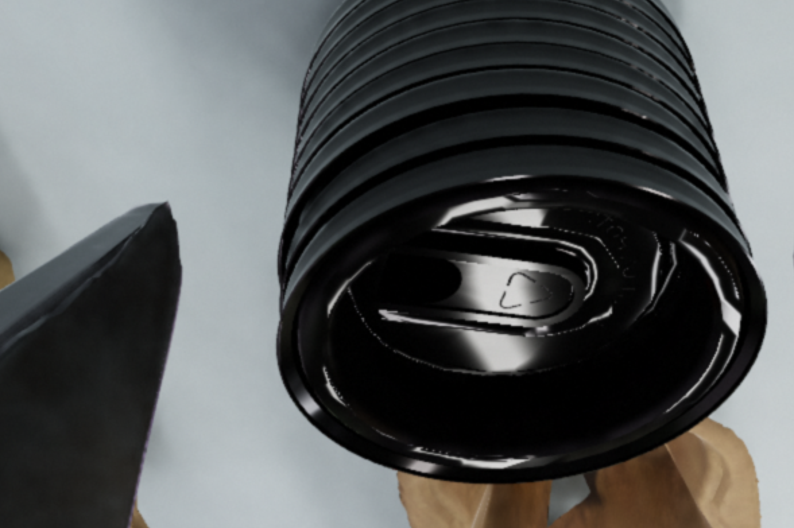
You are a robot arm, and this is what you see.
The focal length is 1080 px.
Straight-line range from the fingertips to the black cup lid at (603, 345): 9.6 cm.
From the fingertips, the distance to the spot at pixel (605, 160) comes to 3.9 cm.
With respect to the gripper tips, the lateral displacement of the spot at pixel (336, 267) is 2.5 cm left.
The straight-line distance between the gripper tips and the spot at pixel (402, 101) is 5.1 cm.
